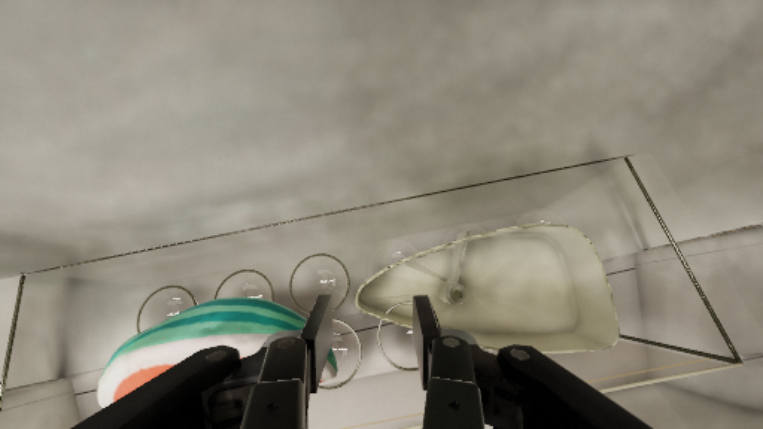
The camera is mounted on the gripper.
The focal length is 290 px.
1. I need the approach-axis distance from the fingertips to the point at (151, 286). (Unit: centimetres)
Looks like 7.8 cm.
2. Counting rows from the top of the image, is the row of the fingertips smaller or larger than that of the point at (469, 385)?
The row number is smaller for the fingertips.
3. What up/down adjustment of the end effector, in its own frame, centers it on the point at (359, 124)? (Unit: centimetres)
Go 9.1 cm up.
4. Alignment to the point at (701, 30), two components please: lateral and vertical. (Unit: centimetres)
The move is 15.0 cm to the right and 13.1 cm up.
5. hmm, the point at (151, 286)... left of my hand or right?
Going by the photo, left.
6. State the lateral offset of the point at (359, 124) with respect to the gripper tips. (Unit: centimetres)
Close to 0.7 cm to the left.
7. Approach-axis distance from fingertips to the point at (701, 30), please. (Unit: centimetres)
Around 1.2 cm to go.
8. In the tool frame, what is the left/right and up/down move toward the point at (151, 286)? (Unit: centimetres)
To line the gripper up with the point at (151, 286) in its own frame, it should move 17.0 cm to the left and 1.7 cm down.
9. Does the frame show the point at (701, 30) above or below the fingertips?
In the frame, the point at (701, 30) is above the fingertips.
